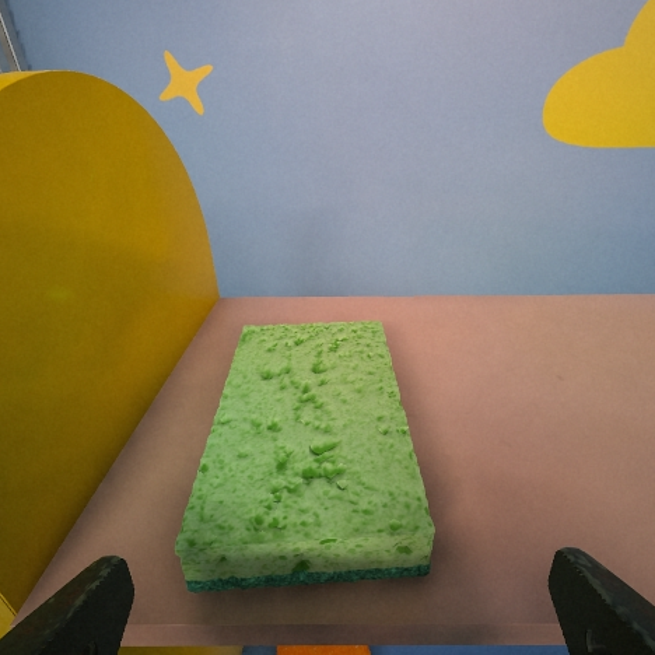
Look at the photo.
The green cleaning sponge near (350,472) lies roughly 4.0 cm from the fingertips.
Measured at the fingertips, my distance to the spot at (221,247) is 40.7 cm.
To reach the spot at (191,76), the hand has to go left.
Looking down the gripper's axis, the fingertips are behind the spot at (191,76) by 36.8 cm.
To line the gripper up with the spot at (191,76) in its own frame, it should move 13.1 cm left and 14.2 cm up.
